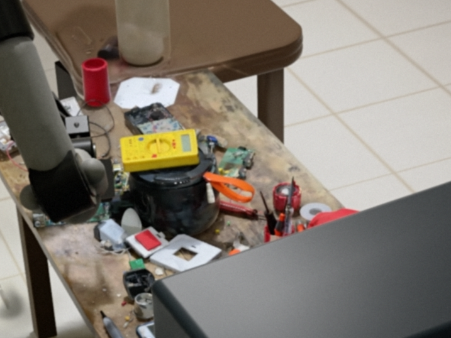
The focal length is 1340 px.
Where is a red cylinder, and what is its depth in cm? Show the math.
Pixel: (90, 81)
Endpoints: (93, 57), (97, 100)
Size in pixels = √((97 − 93)² + (100 − 57)²) = 43 px
Physical size ≈ 8.8 cm
Distance from the camera = focal length × physical size / size in pixels = 1340 × 8.8 / 43 = 274.2 cm
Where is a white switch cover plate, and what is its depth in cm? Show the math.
Pixel: (172, 262)
Endpoints: (151, 262), (207, 243)
Size in pixels = √((207 − 151)² + (262 − 243)²) = 59 px
Physical size ≈ 10.3 cm
Distance from the camera = focal length × physical size / size in pixels = 1340 × 10.3 / 59 = 233.9 cm
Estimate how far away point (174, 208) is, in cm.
229.4
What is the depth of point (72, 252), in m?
2.332
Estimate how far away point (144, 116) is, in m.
2.677
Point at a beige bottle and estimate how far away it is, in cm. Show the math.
Pixel: (148, 4)
Endpoints: (115, 3), (168, 1)
Size in pixels = √((168 − 115)² + (3 − 1)²) = 53 px
Physical size ≈ 11.2 cm
Distance from the camera = focal length × physical size / size in pixels = 1340 × 11.2 / 53 = 283.2 cm
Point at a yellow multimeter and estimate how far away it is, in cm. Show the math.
Pixel: (151, 145)
Endpoints: (121, 155), (197, 146)
Size in pixels = √((197 − 121)² + (155 − 146)²) = 77 px
Physical size ≈ 13.2 cm
Distance from the camera = focal length × physical size / size in pixels = 1340 × 13.2 / 77 = 229.7 cm
